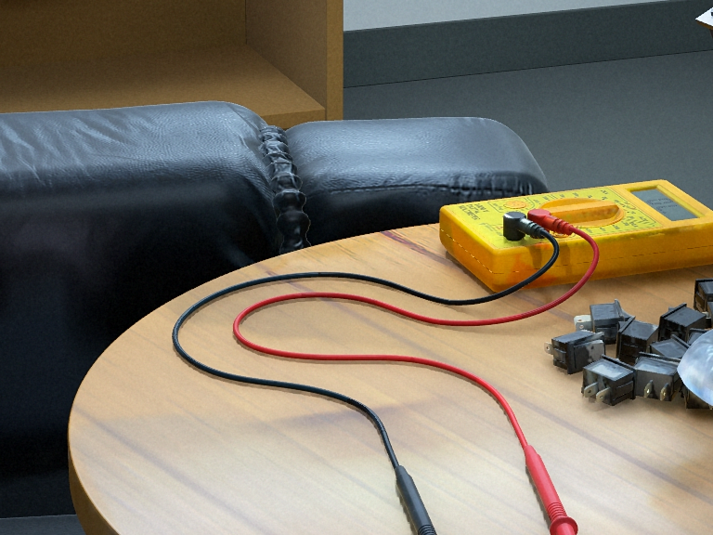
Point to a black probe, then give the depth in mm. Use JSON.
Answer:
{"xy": [411, 490], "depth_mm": 928}

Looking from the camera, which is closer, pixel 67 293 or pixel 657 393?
pixel 657 393

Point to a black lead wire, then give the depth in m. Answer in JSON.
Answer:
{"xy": [333, 394], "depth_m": 1.024}

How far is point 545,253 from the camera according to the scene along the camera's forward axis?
44.75 inches

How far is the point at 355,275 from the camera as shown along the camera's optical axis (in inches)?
45.47

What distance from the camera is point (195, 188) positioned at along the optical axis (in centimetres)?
122.8

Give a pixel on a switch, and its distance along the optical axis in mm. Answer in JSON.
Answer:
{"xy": [606, 379], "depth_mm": 1016}

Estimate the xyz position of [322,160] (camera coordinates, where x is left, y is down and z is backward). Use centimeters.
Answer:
(1.8, -5.6, -128.1)

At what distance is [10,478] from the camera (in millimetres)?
1270

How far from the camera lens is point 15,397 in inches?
48.71

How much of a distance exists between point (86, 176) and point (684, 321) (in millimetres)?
325

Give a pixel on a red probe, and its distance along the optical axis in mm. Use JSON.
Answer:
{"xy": [562, 518], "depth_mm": 900}

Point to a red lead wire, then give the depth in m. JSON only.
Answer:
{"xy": [289, 296], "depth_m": 1.130}

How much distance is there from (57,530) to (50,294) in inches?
4.64

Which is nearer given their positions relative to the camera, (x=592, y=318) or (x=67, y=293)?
(x=592, y=318)

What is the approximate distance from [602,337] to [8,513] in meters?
0.376

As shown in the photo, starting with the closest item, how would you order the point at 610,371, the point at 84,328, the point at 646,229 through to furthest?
1. the point at 610,371
2. the point at 646,229
3. the point at 84,328

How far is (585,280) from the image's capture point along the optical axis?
110.4 centimetres

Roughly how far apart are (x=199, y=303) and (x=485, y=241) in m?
0.137

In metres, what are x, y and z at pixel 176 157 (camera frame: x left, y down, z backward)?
(0.091, -0.056, -1.243)

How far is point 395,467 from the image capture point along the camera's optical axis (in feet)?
3.147

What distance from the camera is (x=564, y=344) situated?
104.9cm
